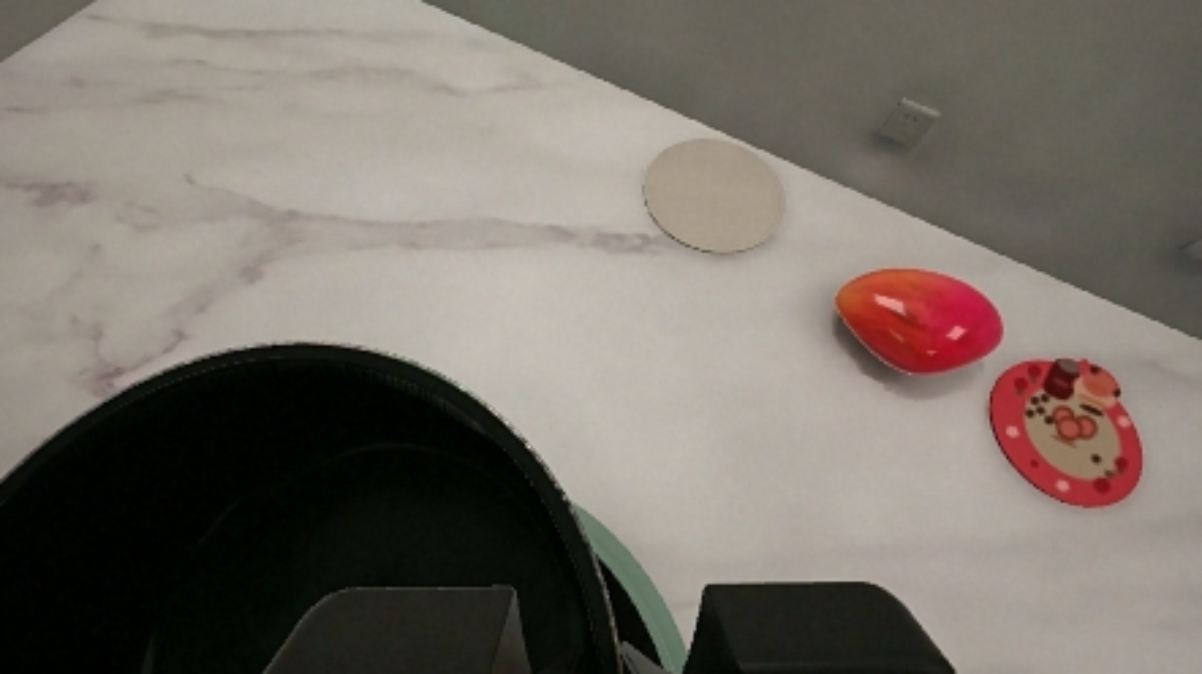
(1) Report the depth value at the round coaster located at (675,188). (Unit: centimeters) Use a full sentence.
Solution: The distance between the camera and the round coaster located at (675,188) comes out to 40 cm.
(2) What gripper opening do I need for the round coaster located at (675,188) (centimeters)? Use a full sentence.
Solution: The breadth of the round coaster located at (675,188) is about 12 cm.
